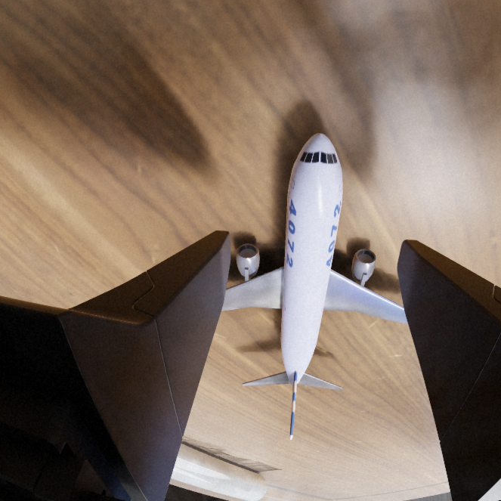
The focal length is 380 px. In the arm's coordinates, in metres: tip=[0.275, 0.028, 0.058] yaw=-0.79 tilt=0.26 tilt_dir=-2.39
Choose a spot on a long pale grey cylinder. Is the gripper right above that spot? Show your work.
Long pale grey cylinder: pixel (217, 468)
Going straight down, the gripper lands at: (315, 240)
Error right in the image ≈ -0.072 m
Error up in the image ≈ -0.389 m
Image right, in the arm's axes = (cos(yaw), sin(yaw)) = (cos(-0.79), sin(-0.79)) = (0.704, -0.710)
Image up, in the arm's axes = (-sin(yaw), cos(yaw)) = (0.710, 0.704)
Move = error right × image right + error up × image up = -0.072 × (0.704, -0.710) + (-0.389) × (0.710, 0.704) = (-0.327, -0.223) m
Goal = tip + move = (0.275, 0.028) + (-0.327, -0.223) = (-0.052, -0.195) m
Length of the move = √((-0.327)² + (-0.223)²) = 0.396 m
Lined up (within 0.02 m)? 0.396 ≥ 0.02, so no
